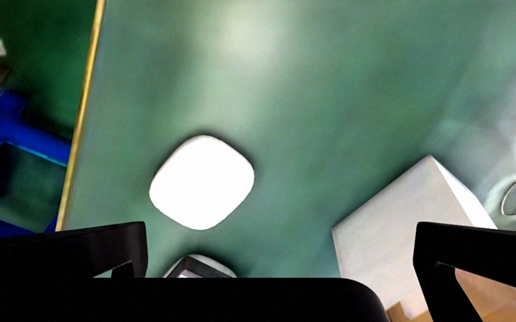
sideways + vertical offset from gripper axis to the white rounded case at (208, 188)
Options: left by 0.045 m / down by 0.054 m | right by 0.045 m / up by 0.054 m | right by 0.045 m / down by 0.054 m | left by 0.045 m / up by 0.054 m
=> left by 0.045 m / down by 0.054 m
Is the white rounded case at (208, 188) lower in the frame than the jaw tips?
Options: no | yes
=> no
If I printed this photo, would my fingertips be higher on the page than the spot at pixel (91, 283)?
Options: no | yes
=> yes
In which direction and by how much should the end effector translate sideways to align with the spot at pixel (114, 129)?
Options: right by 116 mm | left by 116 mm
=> left by 116 mm
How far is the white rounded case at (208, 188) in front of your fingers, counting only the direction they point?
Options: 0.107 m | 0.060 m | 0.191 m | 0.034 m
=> 0.191 m
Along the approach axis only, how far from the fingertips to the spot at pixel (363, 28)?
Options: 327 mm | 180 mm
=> 180 mm
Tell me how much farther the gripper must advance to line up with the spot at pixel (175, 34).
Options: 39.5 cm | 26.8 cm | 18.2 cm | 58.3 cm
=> 18.2 cm
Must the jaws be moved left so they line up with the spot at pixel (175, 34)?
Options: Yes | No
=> Yes
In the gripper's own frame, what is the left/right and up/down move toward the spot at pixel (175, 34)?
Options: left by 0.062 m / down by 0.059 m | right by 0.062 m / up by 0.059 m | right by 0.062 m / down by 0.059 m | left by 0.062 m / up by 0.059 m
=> left by 0.062 m / up by 0.059 m
